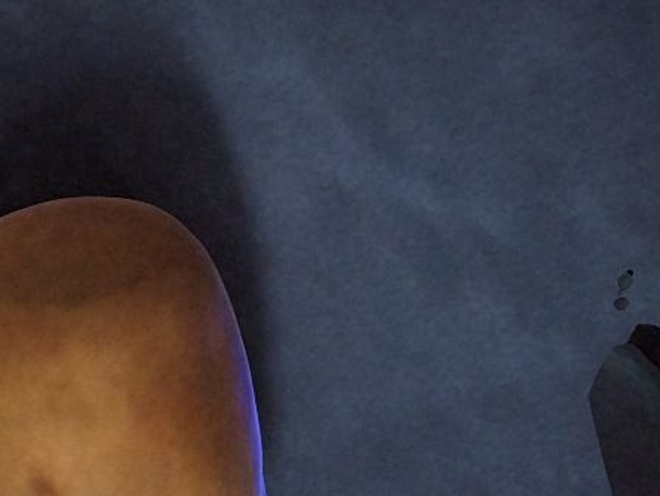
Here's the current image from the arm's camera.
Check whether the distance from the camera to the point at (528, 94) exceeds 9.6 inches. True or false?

False.

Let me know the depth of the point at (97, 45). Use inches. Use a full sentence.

The depth of the point at (97, 45) is 7 inches.

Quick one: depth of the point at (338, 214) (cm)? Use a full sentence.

The camera is separated from the point at (338, 214) by 18 centimetres.

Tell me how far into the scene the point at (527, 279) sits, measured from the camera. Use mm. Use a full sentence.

Seen from the camera, the point at (527, 279) lies at a depth of 182 millimetres.

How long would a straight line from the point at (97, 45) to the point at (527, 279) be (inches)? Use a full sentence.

The actual distance between the point at (97, 45) and the point at (527, 279) is close to 3 inches.

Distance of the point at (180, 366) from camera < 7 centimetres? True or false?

False.

